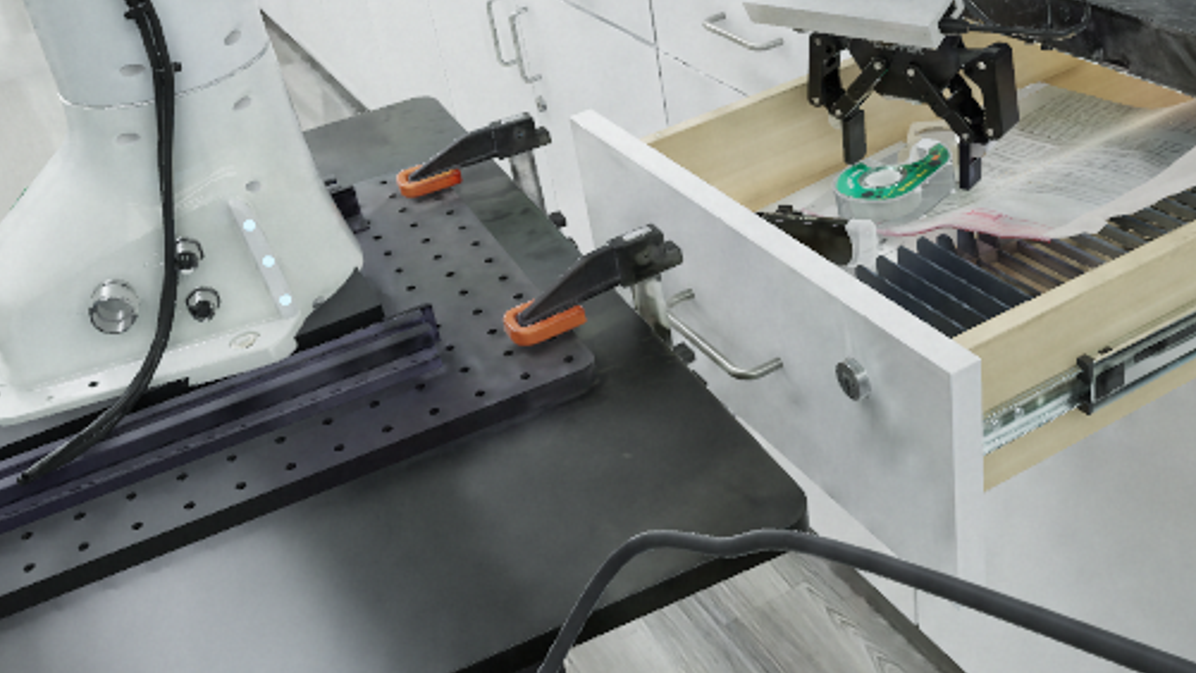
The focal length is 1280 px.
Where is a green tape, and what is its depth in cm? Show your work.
Position in the image: (896, 187)
Opposite edges: (838, 208), (952, 168)
Size in the image = sqrt((952 - 838)^2 + (208 - 168)^2) = 121 px
True size ≈ 8.6 cm
Distance = focal length * true size / size in the image = 1280 * 8.6 / 121 = 91.0 cm
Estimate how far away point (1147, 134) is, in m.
0.907
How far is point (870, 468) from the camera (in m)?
0.711
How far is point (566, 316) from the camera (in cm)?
69.7
